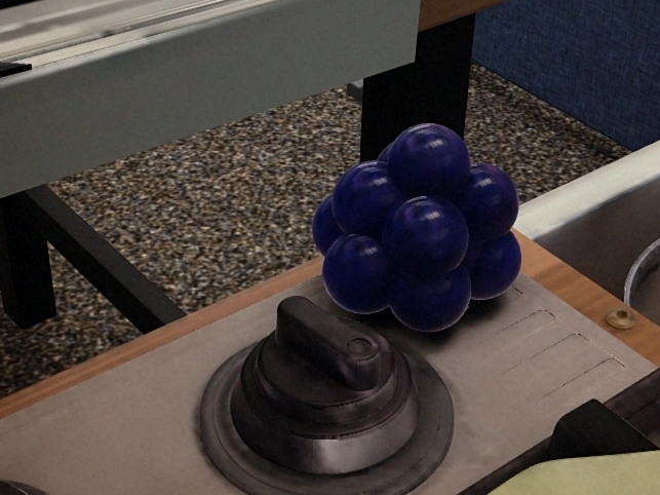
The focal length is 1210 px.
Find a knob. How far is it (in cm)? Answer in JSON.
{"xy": [318, 401], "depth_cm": 21.7}
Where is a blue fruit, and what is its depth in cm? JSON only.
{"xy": [428, 208], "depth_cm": 24.3}
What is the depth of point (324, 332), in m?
0.221
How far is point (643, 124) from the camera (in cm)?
128.3
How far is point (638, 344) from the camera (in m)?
0.275
